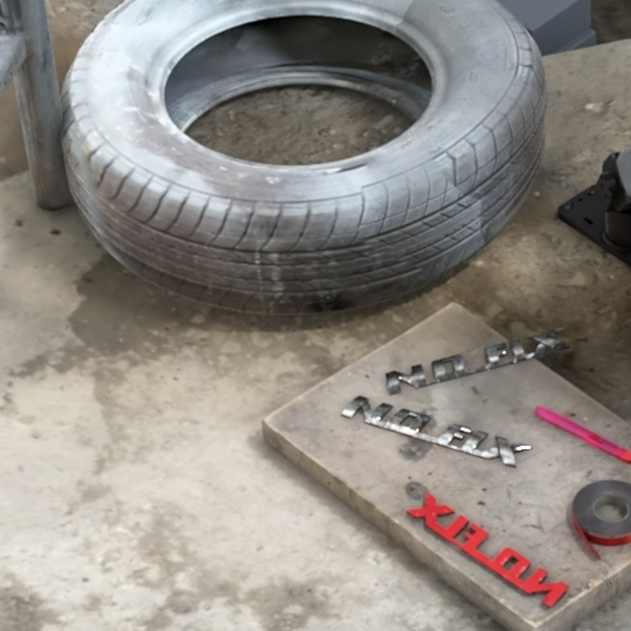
Question: Could you check if pixel (343,100) is closer to the camera than 9 metres?
Answer: Yep.

Question: Depth of the silver letter strip seen at (455,432) from the viewer?
Answer: 4.41 metres.

Question: Looking at this photo, what's the depth of the flat rectangular slab seen at (329,442)?
Answer: 4.42 metres.

Question: Estimate how far from the lens pixel (362,580) is.
Answer: 4.32 metres.

